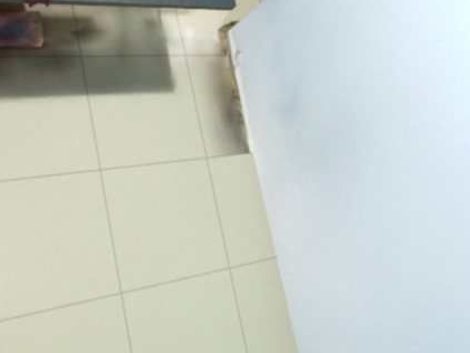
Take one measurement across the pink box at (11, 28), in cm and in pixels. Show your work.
Physical size ≈ 11.0 cm
Opposite edges: (11, 12), (11, 45)
Size in the image = 45 - 12 = 33 px
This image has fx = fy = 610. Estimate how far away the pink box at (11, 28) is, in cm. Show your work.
Depth = focal length * physical size / size in the image = 610 * 11.0 / 33 = 203.3 cm
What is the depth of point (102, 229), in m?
1.962
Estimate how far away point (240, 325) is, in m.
2.114
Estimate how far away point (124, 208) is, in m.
2.021
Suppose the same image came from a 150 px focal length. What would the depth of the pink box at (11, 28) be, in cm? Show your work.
Depth = focal length * physical size / size in the image = 150 * 11.0 / 33 = 50.0 cm
